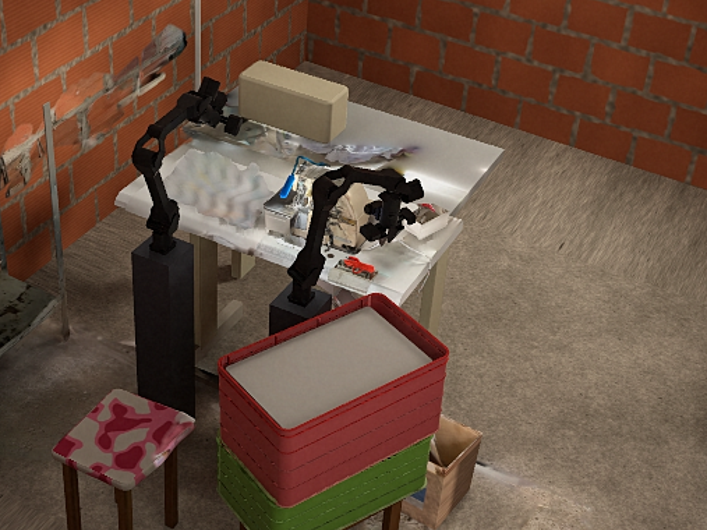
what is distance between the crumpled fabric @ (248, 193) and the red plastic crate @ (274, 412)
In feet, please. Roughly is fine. approx. 4 feet
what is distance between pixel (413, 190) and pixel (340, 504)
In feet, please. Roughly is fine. approx. 3 feet
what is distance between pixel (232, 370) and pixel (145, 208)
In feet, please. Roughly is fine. approx. 3 feet
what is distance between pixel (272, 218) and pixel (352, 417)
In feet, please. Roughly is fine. approx. 3 feet
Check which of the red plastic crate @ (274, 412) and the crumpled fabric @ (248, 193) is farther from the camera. the crumpled fabric
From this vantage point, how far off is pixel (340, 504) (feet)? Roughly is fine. approx. 12 feet
